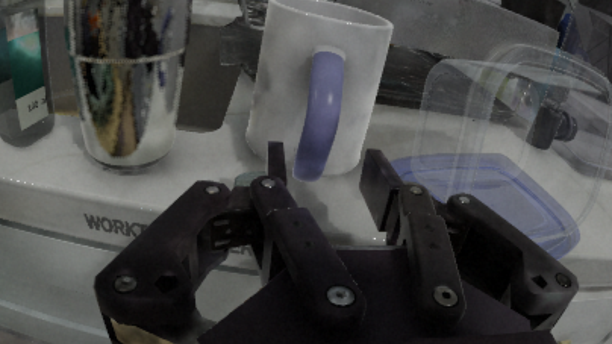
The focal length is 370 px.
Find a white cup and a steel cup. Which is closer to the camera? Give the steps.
White cup: at (303, 75), depth ≈ 19.6 cm
Steel cup: at (147, 26), depth ≈ 15.2 cm
Compare the depths: 15.2 < 19.6
Closer to the camera: steel cup
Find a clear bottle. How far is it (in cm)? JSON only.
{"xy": [9, 76], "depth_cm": 17.5}
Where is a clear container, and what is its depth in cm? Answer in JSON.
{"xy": [561, 143], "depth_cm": 21.5}
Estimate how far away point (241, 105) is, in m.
0.30
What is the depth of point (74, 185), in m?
0.19
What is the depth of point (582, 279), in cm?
21.1
